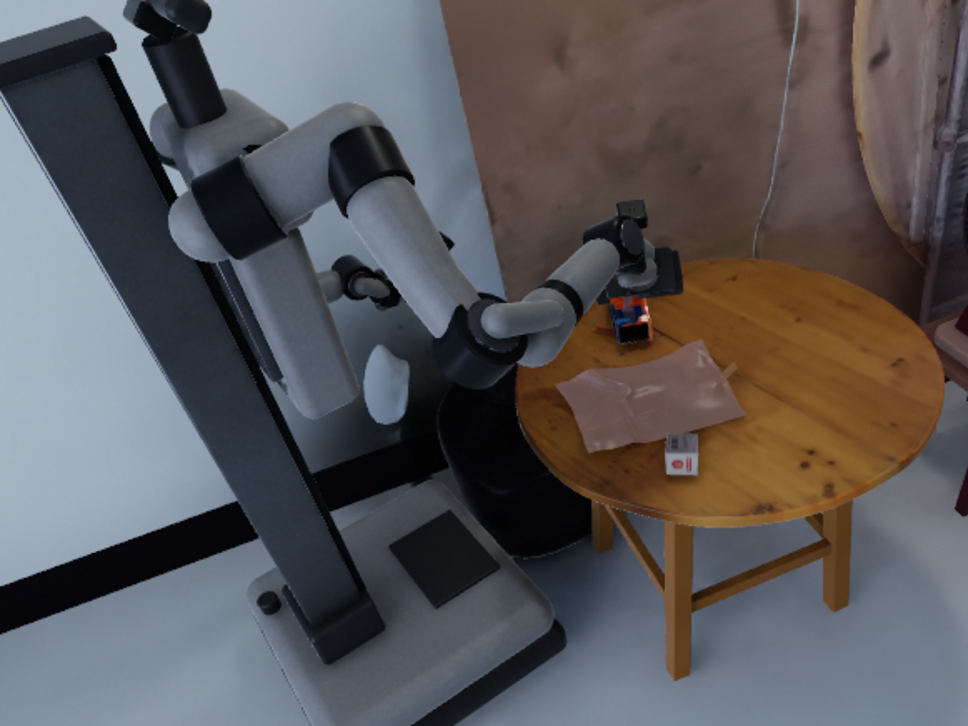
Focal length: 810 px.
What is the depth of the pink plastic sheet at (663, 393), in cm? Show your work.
Real size ≈ 24.5 cm
Edges: (575, 418), (724, 377)
Size in the image = √((724 − 575)² + (418 − 377)²) = 155 px
Depth = focal length × real size ÷ size in the image = 810 × 24.5 ÷ 155 = 128.0 cm
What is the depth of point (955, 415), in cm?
192.1
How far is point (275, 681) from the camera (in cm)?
167.8
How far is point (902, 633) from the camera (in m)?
1.54
